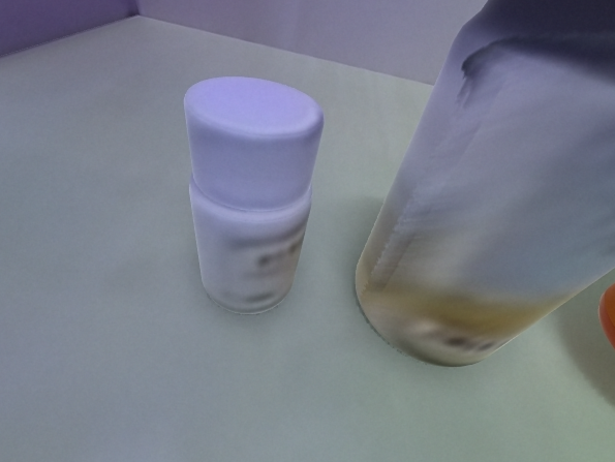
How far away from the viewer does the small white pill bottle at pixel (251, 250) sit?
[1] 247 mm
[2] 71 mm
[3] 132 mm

2

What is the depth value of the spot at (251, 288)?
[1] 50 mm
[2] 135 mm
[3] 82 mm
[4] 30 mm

3

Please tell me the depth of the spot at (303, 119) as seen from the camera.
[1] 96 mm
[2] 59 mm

2

